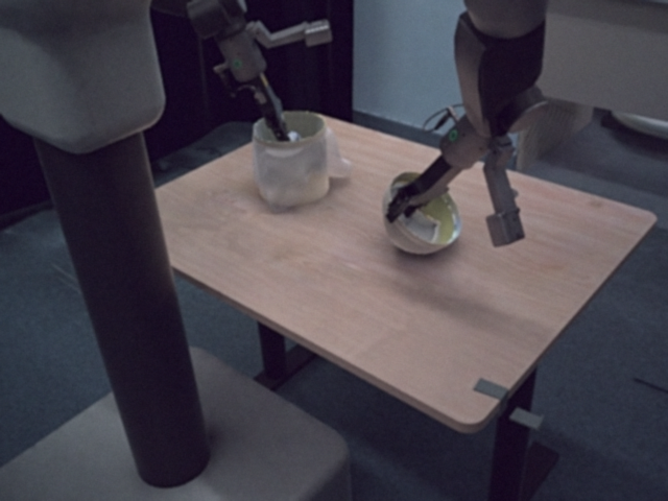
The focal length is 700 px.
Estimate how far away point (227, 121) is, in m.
2.769
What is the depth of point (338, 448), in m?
1.227
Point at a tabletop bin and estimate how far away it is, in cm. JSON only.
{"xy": [291, 172], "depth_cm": 120.4}
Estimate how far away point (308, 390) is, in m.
1.699
